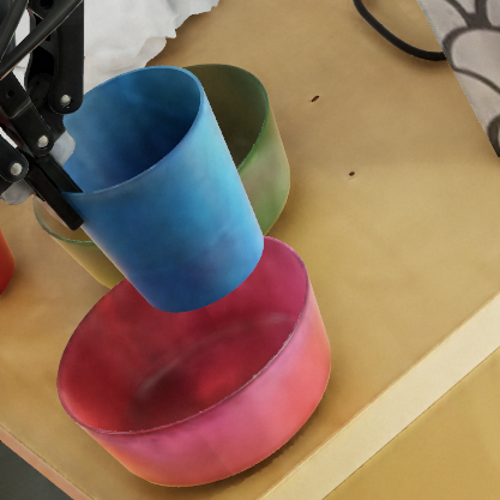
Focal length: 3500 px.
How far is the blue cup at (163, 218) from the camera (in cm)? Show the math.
Physical size ≈ 10.4 cm
Edges: (106, 81), (200, 308)
Size in the image = sqrt((200 - 106)^2 + (308 - 81)^2) = 246 px
Depth = focal length * physical size / size in the image = 3500 * 10.4 / 246 = 148.0 cm
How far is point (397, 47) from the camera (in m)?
1.66
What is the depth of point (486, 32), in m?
1.51
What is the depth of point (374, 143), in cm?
161.4
